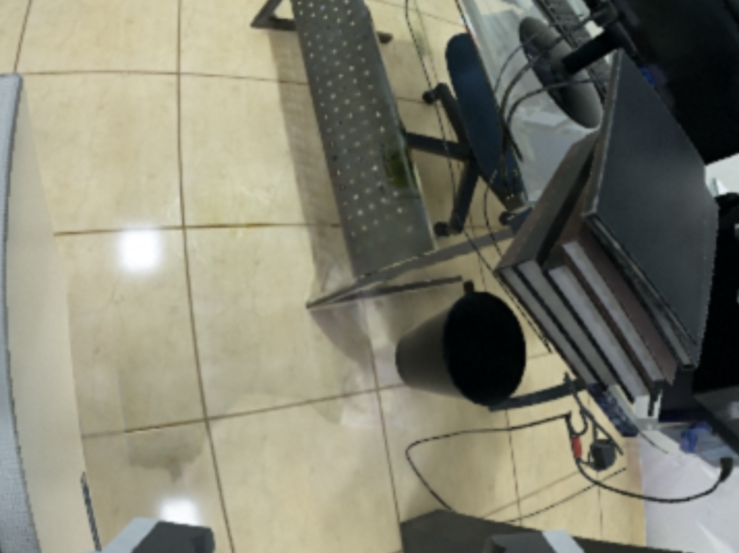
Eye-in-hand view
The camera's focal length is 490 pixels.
How wide is the waste basket seen at <427, 359> (cm)?
Answer:
around 34.9 cm
How far off is the open grey file drawer seen at <7, 233> from whoever took this picture (cm)?
Answer:
around 12.3 cm
At what distance from the camera does the waste basket seen at <427, 359> appear (cm)?
Answer:
around 117.6 cm
